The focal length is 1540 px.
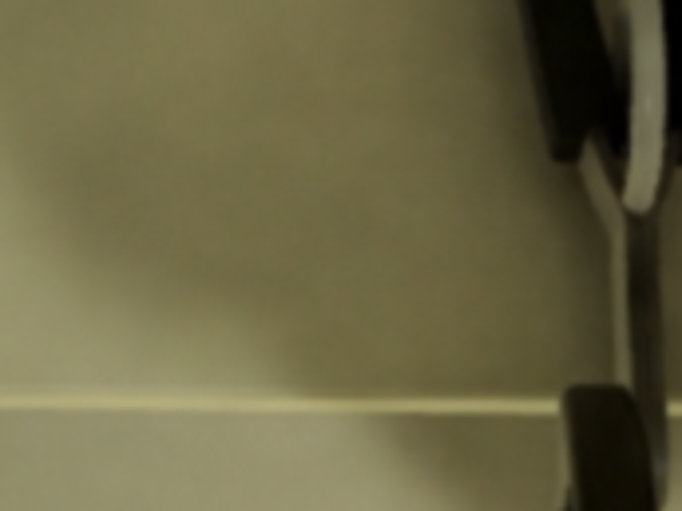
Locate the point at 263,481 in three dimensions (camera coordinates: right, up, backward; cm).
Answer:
(-1.4, -4.0, -27.8)

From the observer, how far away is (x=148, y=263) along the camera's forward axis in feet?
0.866

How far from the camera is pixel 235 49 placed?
0.886 feet

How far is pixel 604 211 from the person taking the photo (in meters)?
0.244

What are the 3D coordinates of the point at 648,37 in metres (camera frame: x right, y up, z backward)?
(0.043, 0.031, -0.214)

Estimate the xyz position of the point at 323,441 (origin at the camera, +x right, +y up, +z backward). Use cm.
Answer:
(-0.3, -3.3, -27.8)

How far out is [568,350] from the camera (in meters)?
0.255

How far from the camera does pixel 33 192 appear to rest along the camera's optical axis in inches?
10.55

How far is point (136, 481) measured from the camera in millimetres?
280

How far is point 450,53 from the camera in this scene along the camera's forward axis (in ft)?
0.875

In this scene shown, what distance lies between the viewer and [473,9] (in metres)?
0.268

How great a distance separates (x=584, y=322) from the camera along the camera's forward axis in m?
0.256
